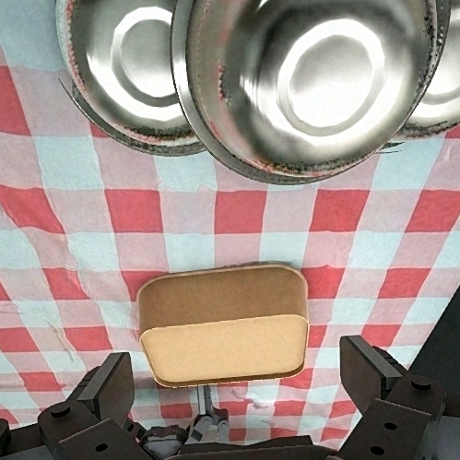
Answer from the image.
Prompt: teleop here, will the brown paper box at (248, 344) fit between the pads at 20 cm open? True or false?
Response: True

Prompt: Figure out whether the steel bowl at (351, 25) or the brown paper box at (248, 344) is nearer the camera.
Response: The steel bowl

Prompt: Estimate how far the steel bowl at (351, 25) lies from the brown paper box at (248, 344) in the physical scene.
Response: 24.6 cm

